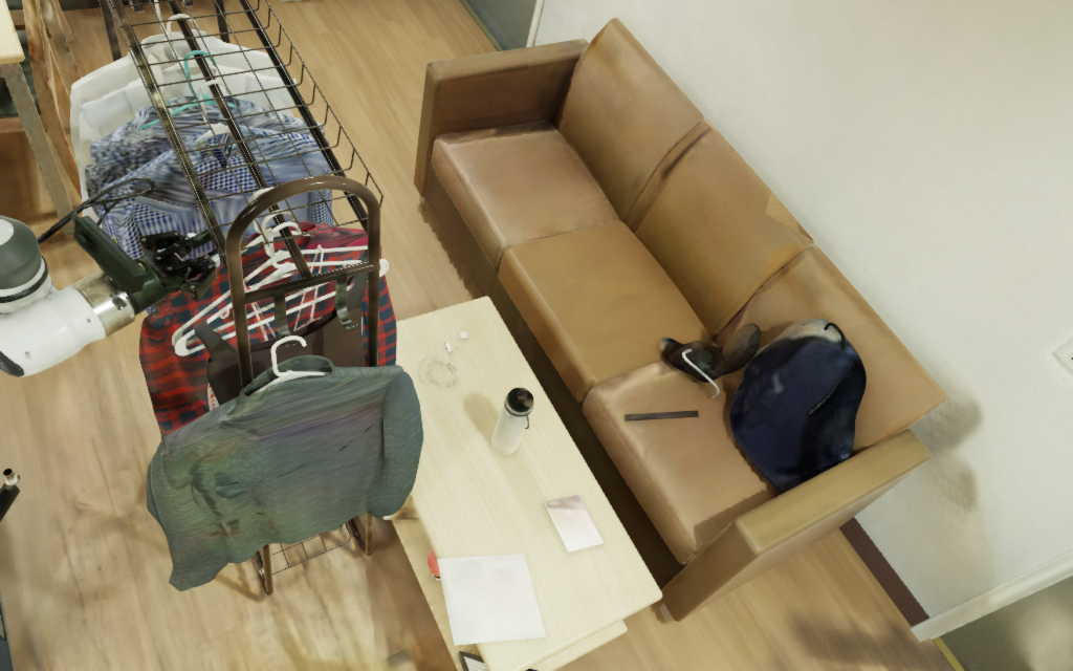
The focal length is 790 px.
[request] How about the white flat sheet seen at x=478, y=608, does it exceed 0.1 m across?
[reply] yes
[request] Please tell me the depth of the clothes rack seen at x=238, y=225 as seen from the camera.
[reply] about 1.03 m
[request] For this image, determine the depth of the white flat sheet seen at x=478, y=608.
[reply] about 1.94 m
